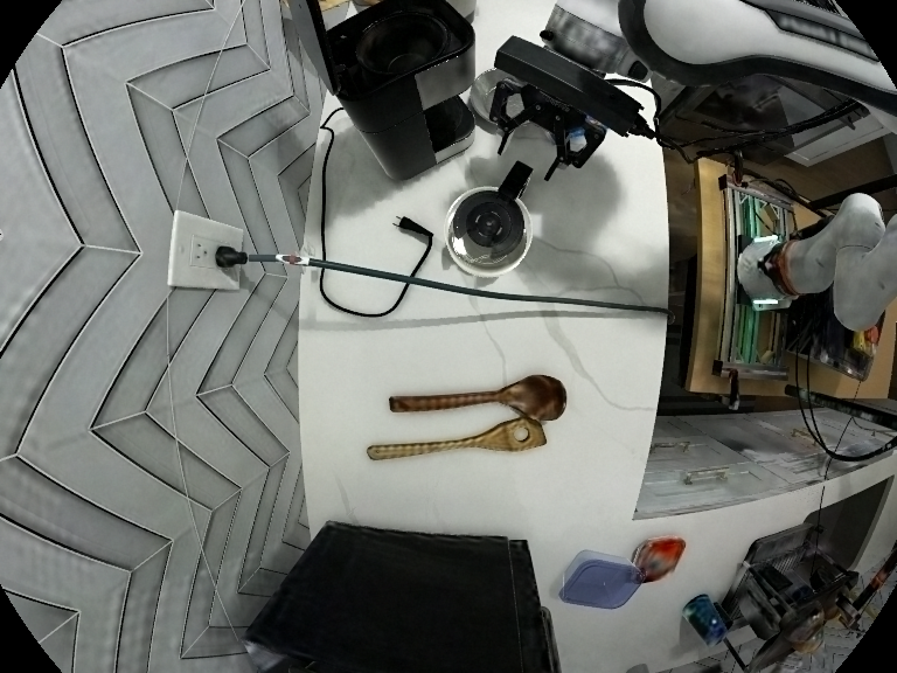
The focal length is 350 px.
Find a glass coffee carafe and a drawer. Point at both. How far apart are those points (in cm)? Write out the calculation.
Glass coffee carafe: pixel (488, 217), depth ≈ 43.9 cm
Drawer: pixel (673, 453), depth ≈ 89.9 cm
Gap across the image ≈ 82.7 cm
Depth gap = 89.9 - 43.9 = 46.0 cm
Distance = sqrt(gap across the image^2 + depth gap^2) = sqrt(82.7^2 + 46.0^2) = 94.6 cm
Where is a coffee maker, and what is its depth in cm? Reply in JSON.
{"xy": [435, 119], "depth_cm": 48.2}
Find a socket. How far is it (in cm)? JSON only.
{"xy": [199, 231], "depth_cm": 30.3}
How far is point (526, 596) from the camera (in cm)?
39.4
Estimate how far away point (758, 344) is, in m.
0.68
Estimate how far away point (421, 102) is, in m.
0.34
